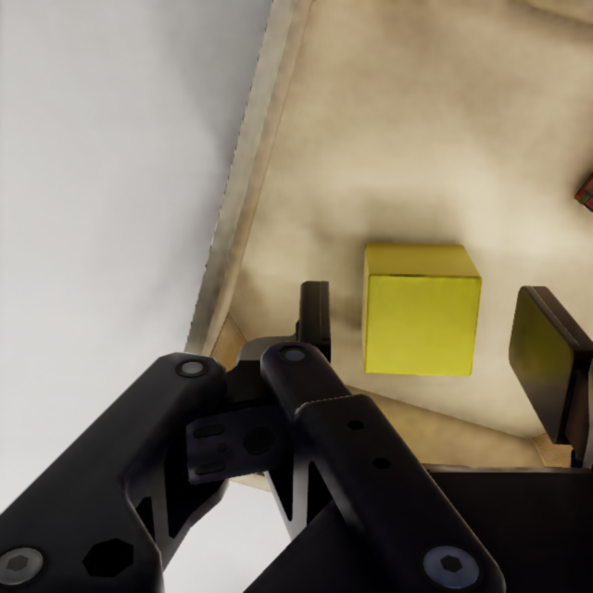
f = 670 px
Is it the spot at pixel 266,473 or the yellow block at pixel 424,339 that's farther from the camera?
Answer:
The yellow block at pixel 424,339
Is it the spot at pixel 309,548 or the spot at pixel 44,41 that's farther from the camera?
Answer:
The spot at pixel 44,41
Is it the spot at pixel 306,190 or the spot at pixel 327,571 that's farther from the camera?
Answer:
The spot at pixel 306,190
